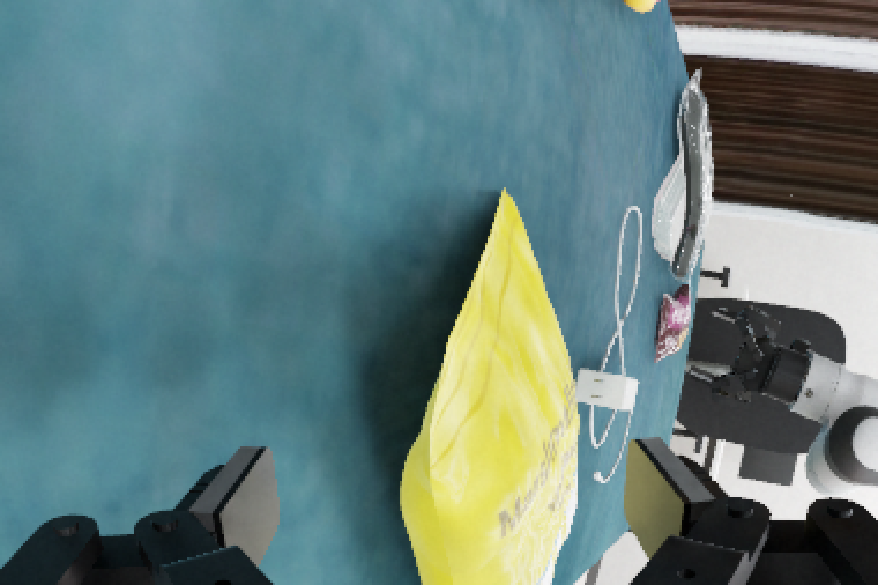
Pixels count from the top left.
If the end effector should aim straight at the point at (564,165), what in-plane move is needed?
Answer: 0.08 m to the right and 0.09 m up.
Which is in closer range of the fingertips, the white charger brick near (611,387) or the yellow marshmallow bag near (456,472)?
Answer: The yellow marshmallow bag.
How far in the gripper's pointing direction does the point at (564,165) lie beyond the fingertips?
Answer: ~0.27 m.
